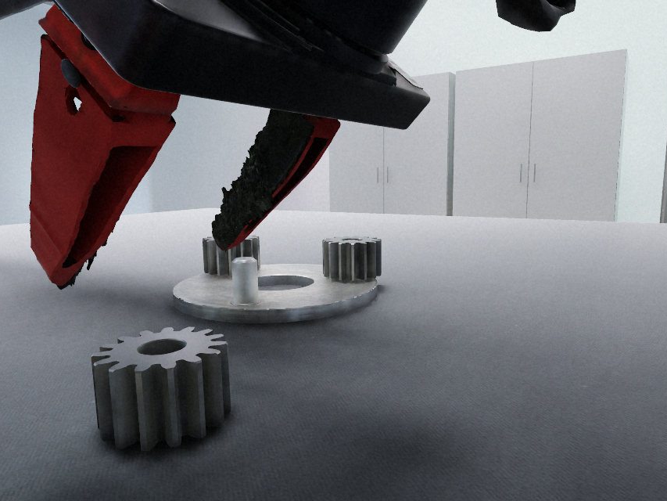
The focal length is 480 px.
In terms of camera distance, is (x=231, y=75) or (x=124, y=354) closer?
(x=231, y=75)

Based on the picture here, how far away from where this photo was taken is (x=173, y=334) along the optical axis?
0.173m

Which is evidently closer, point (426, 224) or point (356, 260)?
point (356, 260)

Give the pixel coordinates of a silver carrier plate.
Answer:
[262, 308]

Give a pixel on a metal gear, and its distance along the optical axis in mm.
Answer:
(342,261), 329 mm

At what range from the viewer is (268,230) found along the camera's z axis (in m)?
0.723

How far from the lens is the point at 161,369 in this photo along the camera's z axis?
0.475 feet

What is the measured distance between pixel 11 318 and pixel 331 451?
0.238 meters

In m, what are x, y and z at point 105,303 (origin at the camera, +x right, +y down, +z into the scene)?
(-0.149, 0.034, 0.317)

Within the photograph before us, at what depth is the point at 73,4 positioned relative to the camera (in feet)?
0.260

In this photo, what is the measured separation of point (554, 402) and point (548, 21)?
124mm

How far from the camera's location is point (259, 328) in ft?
0.851

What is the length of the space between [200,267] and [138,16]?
0.380 m

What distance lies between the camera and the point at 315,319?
0.273 m

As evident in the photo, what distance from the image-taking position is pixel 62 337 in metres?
0.251

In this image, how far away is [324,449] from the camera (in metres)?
0.144

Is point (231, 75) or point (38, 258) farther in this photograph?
point (38, 258)

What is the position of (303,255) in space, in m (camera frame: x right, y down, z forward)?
(-0.031, 0.005, 0.493)

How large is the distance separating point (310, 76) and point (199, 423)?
108 millimetres
